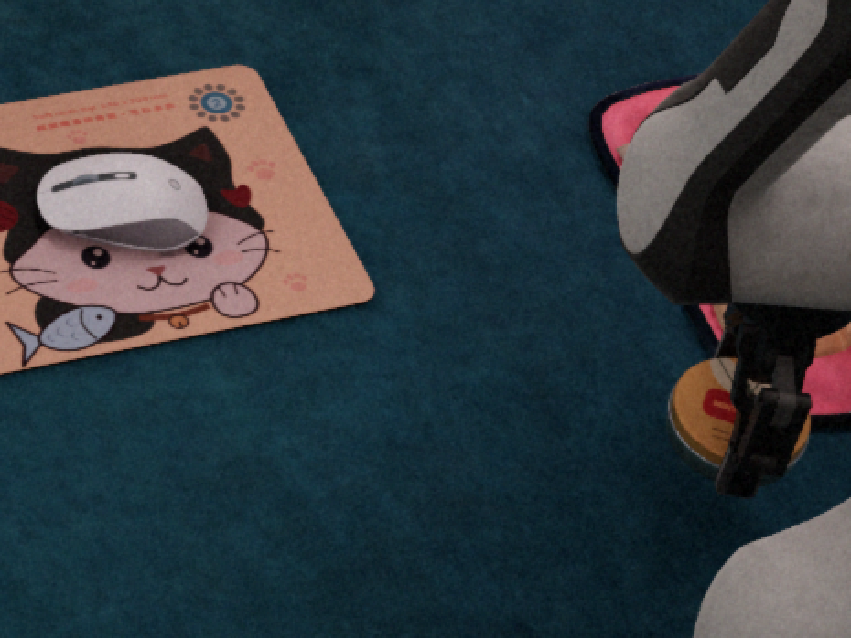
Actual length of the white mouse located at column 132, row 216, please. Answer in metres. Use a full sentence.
The actual length of the white mouse located at column 132, row 216 is close to 0.10 meters.
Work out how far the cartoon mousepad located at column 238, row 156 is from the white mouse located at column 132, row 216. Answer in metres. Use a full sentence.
The distance from the cartoon mousepad located at column 238, row 156 to the white mouse located at column 132, row 216 is 0.11 meters.
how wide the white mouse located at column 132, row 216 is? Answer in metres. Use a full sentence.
Width-wise, the white mouse located at column 132, row 216 comes in at 0.06 meters.
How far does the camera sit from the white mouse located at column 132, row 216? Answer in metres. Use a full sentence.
The distance between the camera and the white mouse located at column 132, row 216 comes out to 1.75 meters.
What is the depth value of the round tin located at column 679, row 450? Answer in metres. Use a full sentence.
Measured from the camera, the round tin located at column 679, row 450 is 1.64 meters away.
